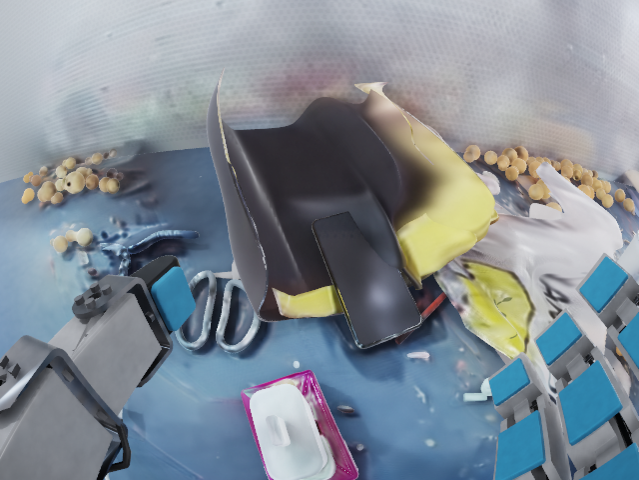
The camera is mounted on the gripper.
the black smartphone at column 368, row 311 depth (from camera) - 256 millimeters
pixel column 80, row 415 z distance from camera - 49 millimeters
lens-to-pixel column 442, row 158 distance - 260 millimeters
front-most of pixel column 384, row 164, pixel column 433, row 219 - Pixel column 433, row 219
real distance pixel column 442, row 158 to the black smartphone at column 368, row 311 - 166 millimeters
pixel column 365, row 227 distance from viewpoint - 301 millimeters
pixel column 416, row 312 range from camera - 254 millimeters
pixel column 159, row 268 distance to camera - 101 millimeters
